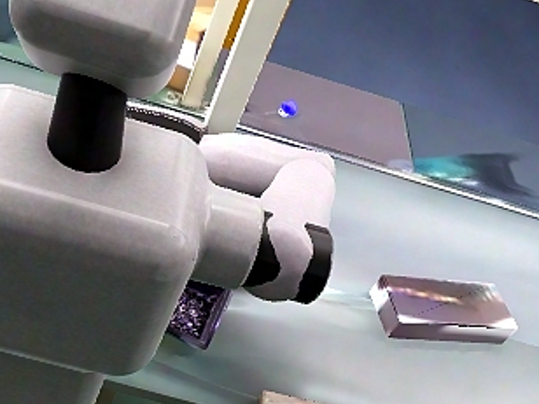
To grasp the shiny rectangular block, what opening width is needed? -> Around 0.12 metres
What is the maximum extent of the shiny rectangular block? -> Around 0.27 metres
Tell me the distance from the camera to the shiny rectangular block. -> Around 1.41 metres
